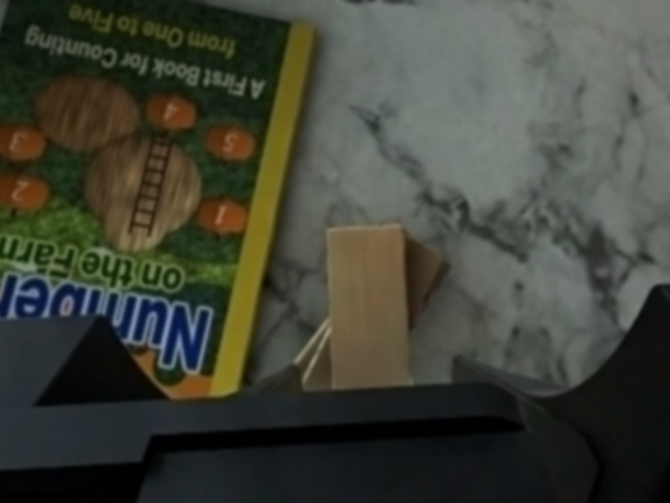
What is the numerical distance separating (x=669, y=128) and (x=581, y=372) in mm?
119

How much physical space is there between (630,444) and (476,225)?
0.162 m

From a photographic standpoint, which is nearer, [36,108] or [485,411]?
[485,411]

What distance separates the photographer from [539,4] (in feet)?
0.669

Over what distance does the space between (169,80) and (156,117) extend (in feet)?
0.057

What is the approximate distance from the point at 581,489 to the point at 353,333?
9.2 centimetres

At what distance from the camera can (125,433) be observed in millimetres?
40

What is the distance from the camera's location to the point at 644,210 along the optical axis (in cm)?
20.9

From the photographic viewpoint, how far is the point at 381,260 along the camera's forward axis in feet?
0.514

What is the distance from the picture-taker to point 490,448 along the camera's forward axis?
3.8cm

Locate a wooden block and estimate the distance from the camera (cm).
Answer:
(359, 344), 15.9 cm

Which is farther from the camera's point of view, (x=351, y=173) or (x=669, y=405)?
(x=351, y=173)

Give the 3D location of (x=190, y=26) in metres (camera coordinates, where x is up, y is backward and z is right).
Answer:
(0.101, -0.206, -0.063)

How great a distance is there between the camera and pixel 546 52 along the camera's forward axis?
20.6 cm

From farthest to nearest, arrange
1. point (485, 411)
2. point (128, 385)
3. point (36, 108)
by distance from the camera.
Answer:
point (36, 108), point (128, 385), point (485, 411)

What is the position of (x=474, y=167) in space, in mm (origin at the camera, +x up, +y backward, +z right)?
(40, -212, 65)

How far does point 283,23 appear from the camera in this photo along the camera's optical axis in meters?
0.205

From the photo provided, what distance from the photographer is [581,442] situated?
0.228 ft
